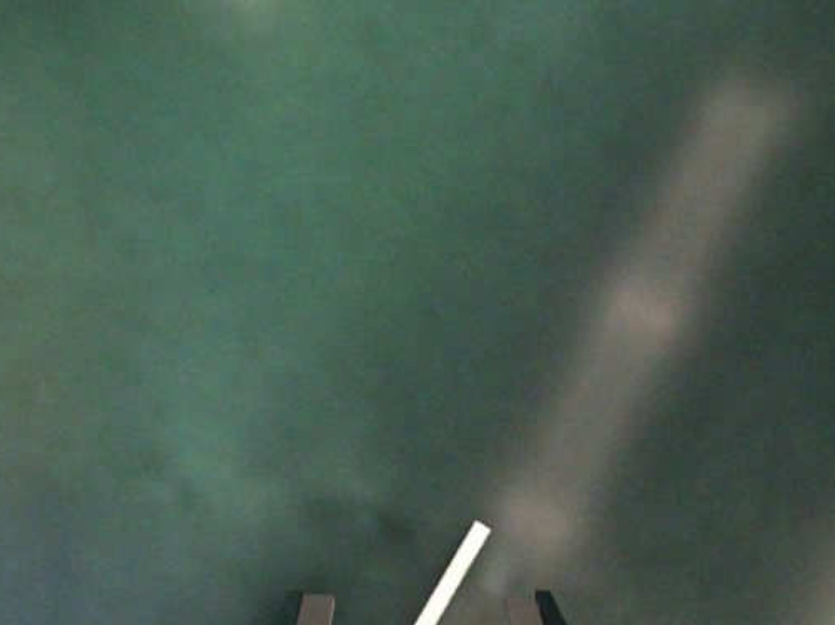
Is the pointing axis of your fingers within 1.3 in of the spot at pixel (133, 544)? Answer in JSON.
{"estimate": false}
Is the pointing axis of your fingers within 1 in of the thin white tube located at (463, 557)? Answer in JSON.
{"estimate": true}
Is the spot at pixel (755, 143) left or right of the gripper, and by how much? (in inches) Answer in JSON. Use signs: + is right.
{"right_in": 4}
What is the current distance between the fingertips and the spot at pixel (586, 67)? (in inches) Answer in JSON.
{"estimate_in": 7}
